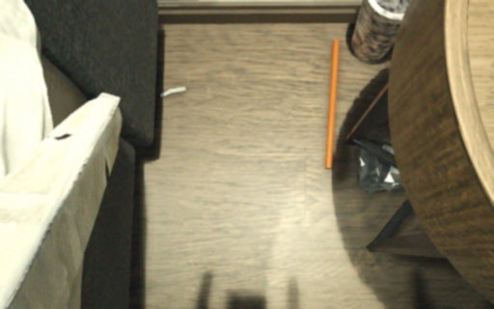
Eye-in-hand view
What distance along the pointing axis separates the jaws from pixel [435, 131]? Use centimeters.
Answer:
19 centimeters
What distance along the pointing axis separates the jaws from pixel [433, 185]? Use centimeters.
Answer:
19 centimeters
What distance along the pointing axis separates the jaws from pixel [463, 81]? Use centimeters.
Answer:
18 centimeters
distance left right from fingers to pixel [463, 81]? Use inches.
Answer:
Right by 4 inches
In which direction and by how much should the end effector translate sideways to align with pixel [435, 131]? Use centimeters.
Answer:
Right by 9 centimeters
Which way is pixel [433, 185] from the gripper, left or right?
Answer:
Right
